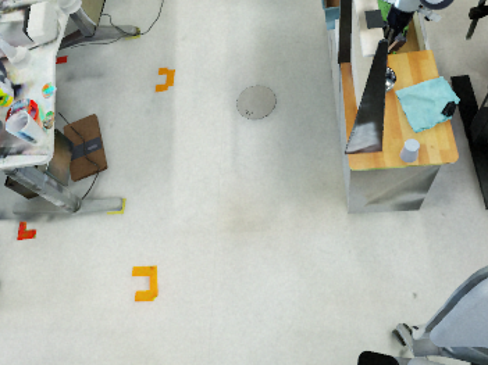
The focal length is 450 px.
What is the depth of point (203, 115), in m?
2.207
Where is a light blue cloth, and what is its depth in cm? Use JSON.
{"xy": [424, 99], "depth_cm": 134.1}
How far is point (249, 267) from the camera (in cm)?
182.7
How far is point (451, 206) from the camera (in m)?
1.743
